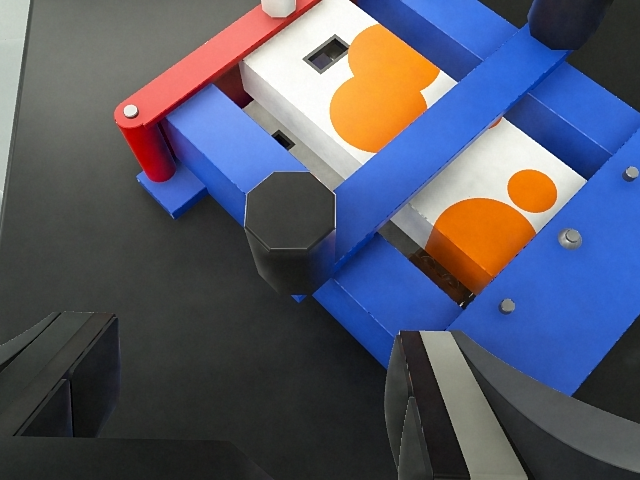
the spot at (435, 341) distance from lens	10.2 cm
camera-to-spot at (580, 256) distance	17.0 cm
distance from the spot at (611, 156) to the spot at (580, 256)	3.8 cm
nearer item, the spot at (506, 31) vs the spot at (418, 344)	The spot at (418, 344)
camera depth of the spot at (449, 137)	18.5 cm
